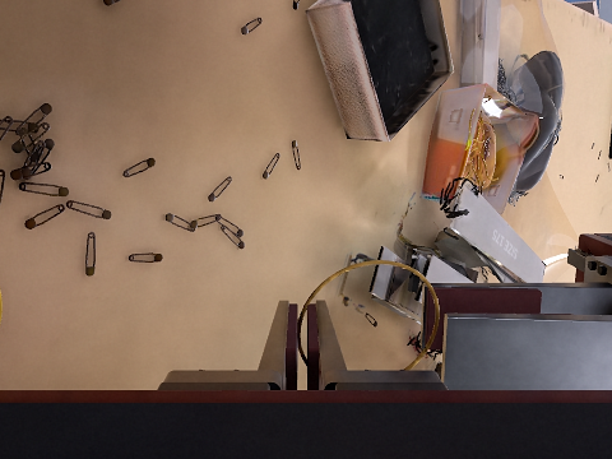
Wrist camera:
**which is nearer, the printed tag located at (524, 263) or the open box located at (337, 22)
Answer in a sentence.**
In the comparison between the printed tag located at (524, 263) and the open box located at (337, 22), the closer to the camera is the open box.

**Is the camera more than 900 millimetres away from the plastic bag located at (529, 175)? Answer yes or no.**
no

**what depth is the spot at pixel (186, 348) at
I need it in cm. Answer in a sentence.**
The estimated depth of the spot at pixel (186, 348) from the camera is 30.8 centimetres.

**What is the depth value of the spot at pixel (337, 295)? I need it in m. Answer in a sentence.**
The spot at pixel (337, 295) is at a depth of 0.408 metres.

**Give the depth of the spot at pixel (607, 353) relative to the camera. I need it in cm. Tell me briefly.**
The depth of the spot at pixel (607, 353) is 17.9 centimetres.

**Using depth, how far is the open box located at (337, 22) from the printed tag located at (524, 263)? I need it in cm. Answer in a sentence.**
The distance separating the open box located at (337, 22) and the printed tag located at (524, 263) is roughly 24.6 centimetres.

